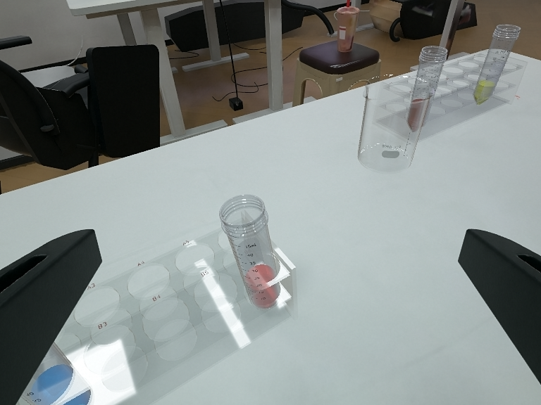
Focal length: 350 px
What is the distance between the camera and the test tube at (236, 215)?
~24.1 centimeters.
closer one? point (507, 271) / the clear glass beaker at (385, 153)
Point (507, 271).
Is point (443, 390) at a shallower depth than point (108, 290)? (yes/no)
Yes.
